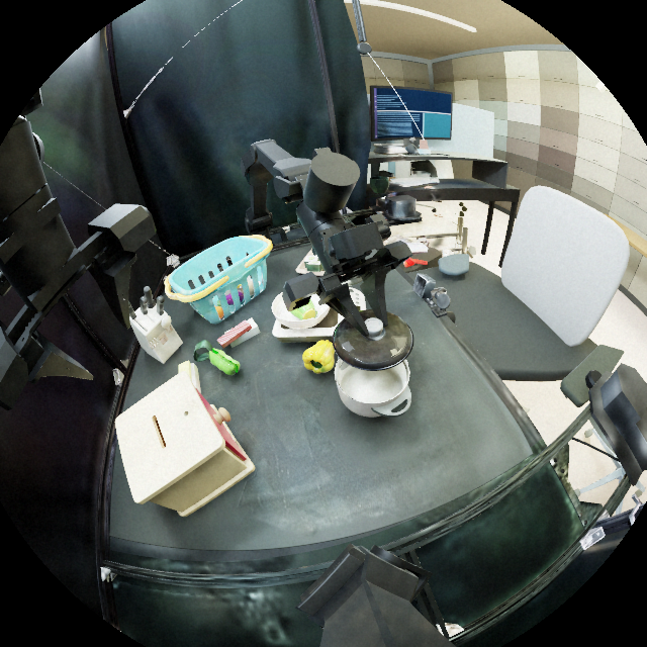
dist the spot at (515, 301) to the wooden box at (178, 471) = 113.5 cm
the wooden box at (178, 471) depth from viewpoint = 22.3 cm
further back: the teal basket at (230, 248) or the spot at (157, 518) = the teal basket at (230, 248)
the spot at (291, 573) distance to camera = 19.5 cm
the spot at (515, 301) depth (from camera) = 81.5 cm
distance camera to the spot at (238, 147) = 79.1 cm
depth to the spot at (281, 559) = 22.2 cm
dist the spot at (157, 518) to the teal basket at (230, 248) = 66.0 cm
